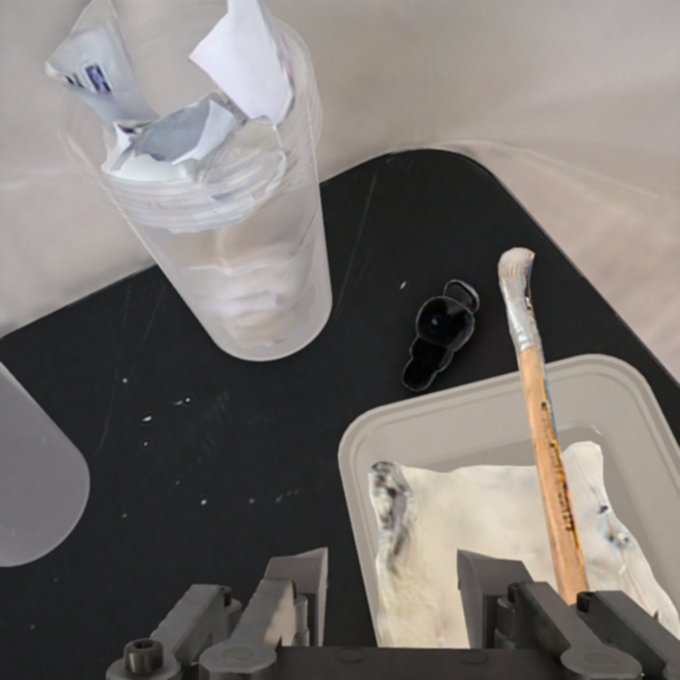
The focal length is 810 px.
[request] how far left or right do the fingers have to go to be in line with the brush located at (x=567, y=568)
Tell me briefly.
[reply] 5.9 centimetres right or so.
[request] how far left or right do the fingers have to go to be in line with the clear container located at (x=269, y=308)
Tell me briefly.
[reply] 4.6 centimetres left or so.
[request] how far left or right do the fingers have to go to be in line with the small black trinket located at (x=438, y=315)
Tell me briefly.
[reply] 2.6 centimetres right or so.
[request] how far left or right do the fingers have to go to be in line with the surface at (x=358, y=297)
Tell me briefly.
[reply] 0.9 centimetres left or so.
[request] how far left or right do the fingers have to go to be in line with the surface at (x=57, y=573)
Tell me briefly.
[reply] 13.5 centimetres left or so.
[request] how far left or right do the fingers have to go to be in line with the surface at (x=107, y=320)
Tell me briefly.
[reply] 13.5 centimetres left or so.
[request] Compute the up-down displacement of the clear container located at (x=269, y=308) from the gripper's pointing axis in the end effector's frame. Answer in a sentence.
[reply] I'd say 7.3 centimetres up.
